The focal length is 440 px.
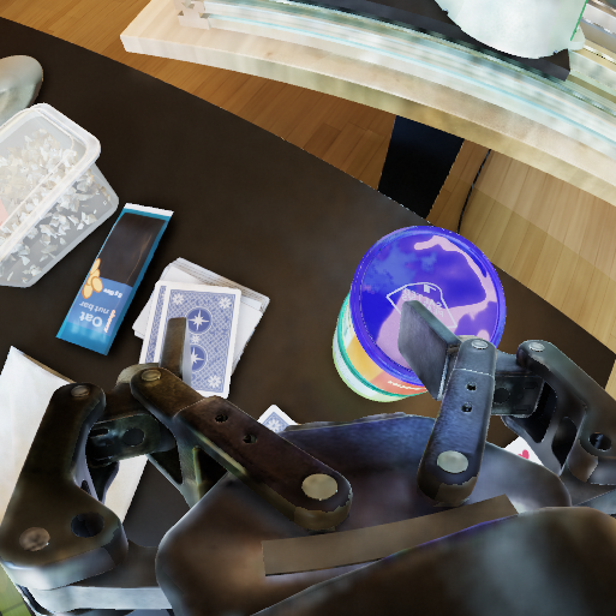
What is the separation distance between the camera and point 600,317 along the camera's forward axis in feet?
3.71

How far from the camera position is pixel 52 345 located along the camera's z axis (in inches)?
13.40

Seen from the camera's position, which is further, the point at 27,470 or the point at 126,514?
the point at 126,514

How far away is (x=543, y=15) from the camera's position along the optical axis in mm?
293

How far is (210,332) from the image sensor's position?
13.37 inches

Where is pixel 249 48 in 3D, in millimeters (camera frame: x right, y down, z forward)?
(-53, -268, 403)

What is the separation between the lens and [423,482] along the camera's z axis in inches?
3.05

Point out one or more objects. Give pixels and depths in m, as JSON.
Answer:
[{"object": "snack bar wrapper", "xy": [126, 244], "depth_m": 0.351}]

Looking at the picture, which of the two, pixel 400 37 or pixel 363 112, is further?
pixel 363 112

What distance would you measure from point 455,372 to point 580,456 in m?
0.04

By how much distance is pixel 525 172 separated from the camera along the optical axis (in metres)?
1.26

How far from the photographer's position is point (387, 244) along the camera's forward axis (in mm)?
237

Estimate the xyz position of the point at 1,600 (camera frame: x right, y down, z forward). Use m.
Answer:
(-0.206, 0.226, 0.220)

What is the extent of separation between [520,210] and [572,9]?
1.01 metres

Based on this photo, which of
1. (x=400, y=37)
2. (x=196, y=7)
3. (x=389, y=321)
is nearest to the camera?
(x=389, y=321)

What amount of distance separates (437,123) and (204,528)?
0.42 meters

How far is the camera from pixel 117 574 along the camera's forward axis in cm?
6.4

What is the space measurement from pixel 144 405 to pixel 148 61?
5.458ft
